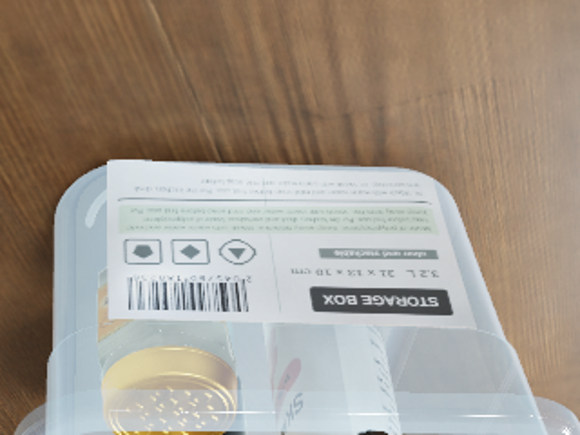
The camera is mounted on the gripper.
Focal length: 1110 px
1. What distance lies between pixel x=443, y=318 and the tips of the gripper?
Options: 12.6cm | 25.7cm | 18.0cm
12.6cm
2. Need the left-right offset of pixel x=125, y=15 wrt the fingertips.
left: 0.6cm
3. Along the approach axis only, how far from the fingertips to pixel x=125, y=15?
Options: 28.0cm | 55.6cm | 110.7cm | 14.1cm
14.1cm
